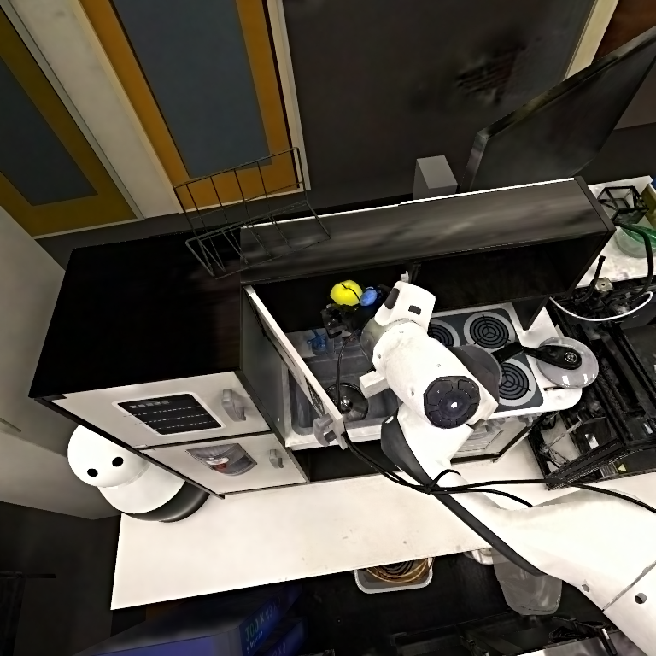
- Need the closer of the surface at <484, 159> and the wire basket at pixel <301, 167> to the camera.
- the wire basket at pixel <301, 167>
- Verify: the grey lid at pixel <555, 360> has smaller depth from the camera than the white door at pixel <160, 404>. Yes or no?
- no
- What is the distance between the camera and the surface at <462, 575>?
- 1909 mm
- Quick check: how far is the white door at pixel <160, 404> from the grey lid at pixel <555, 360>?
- 815 mm
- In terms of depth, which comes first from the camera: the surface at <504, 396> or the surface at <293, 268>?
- the surface at <293, 268>
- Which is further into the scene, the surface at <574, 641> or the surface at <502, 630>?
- the surface at <502, 630>
